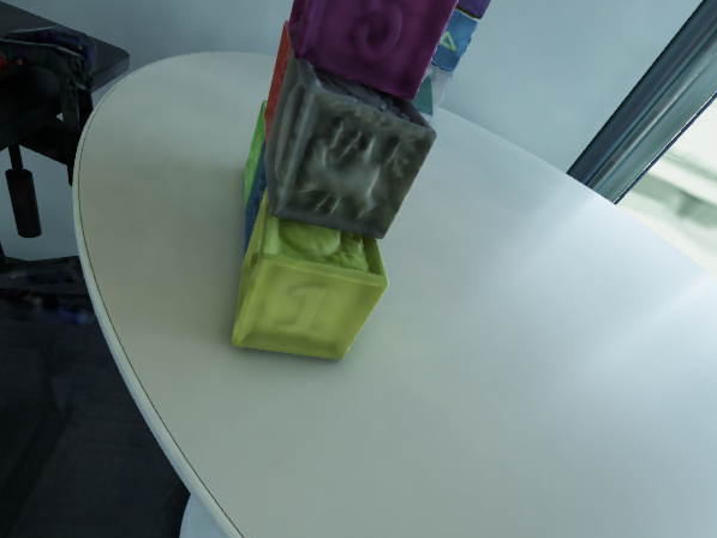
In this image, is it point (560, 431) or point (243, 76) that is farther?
point (243, 76)

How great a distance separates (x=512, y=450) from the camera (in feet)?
0.621

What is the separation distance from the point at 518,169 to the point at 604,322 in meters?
0.398

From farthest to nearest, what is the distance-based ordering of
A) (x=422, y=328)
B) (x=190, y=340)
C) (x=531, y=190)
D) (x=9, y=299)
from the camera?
(x=531, y=190), (x=9, y=299), (x=422, y=328), (x=190, y=340)

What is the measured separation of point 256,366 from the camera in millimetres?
168

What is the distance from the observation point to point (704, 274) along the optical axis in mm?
648

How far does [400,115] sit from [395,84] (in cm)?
1.8

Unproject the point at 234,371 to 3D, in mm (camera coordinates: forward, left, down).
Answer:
(162, 53, 44)

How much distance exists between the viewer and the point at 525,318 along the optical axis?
293 millimetres

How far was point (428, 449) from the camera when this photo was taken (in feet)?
0.560

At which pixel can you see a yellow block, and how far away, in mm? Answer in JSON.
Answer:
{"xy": [328, 297], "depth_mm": 164}

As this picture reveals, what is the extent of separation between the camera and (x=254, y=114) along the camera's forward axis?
0.380 metres

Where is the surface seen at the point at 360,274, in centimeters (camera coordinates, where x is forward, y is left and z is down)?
(15.4, -0.1, 0.2)

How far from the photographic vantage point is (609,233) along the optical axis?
59.5cm

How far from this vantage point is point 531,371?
9.65 inches

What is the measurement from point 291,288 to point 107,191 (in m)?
0.136

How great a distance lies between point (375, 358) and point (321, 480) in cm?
7.0

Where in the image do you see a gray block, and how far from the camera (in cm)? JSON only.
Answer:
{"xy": [338, 144], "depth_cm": 14.8}

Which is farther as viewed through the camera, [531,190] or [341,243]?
[531,190]

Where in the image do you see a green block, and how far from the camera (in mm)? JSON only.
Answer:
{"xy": [252, 159], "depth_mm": 272}
